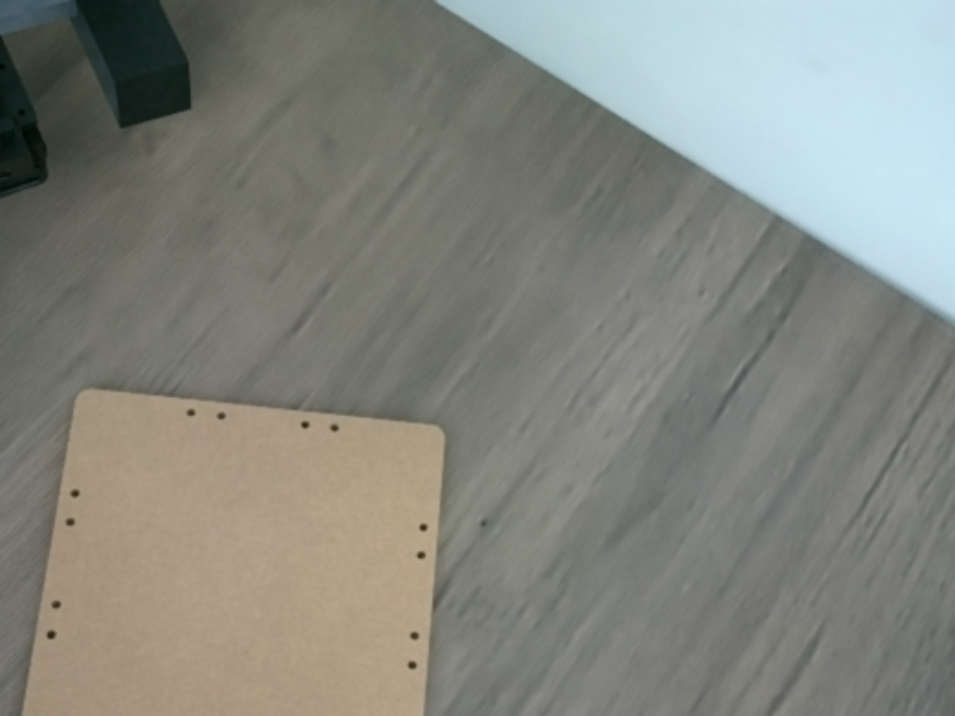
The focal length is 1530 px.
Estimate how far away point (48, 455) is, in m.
0.609
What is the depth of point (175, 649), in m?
0.588
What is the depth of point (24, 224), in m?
0.641
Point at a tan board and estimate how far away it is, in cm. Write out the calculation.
Pixel: (219, 528)
Opposite edges: (46, 570), (432, 600)
Size in the image = √((432 − 46)² + (600 − 570)²) = 387 px
Physical size ≈ 14.9 cm
Depth = focal length × physical size / size in the image = 1530 × 14.9 / 387 = 58.9 cm
